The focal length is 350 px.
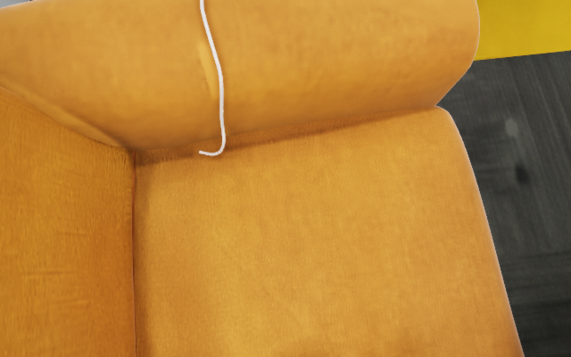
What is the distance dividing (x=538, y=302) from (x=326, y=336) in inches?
30.67

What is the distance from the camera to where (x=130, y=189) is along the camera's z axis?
50.8 centimetres

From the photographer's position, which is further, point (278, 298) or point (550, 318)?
point (550, 318)

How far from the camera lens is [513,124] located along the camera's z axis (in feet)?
3.48

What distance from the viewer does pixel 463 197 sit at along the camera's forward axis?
1.764 feet

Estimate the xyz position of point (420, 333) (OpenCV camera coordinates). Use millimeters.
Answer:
(183, 210, 471)

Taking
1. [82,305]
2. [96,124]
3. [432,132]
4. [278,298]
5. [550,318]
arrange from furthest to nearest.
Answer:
[550,318] → [432,132] → [278,298] → [96,124] → [82,305]

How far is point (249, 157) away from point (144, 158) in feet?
0.54

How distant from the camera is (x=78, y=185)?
1.369 ft

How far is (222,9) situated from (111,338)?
40.8cm

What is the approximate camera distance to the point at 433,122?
57.0 cm

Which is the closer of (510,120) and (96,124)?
(96,124)

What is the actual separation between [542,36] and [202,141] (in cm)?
122.1

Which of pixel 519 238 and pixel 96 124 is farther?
pixel 519 238

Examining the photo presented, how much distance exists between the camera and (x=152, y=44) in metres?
0.40

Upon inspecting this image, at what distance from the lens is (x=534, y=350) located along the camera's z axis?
892 millimetres

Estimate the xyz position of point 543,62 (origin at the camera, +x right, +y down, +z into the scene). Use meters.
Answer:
(0.835, -0.373, 1.125)

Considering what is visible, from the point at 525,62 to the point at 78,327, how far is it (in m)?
1.35

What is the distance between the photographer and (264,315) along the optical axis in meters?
0.47

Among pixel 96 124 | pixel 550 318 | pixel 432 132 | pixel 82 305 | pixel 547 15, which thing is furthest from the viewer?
pixel 547 15

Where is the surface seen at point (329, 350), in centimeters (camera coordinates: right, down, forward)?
(5.8, 22.6, 45.8)

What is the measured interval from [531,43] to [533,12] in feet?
0.42

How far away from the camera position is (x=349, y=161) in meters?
0.54
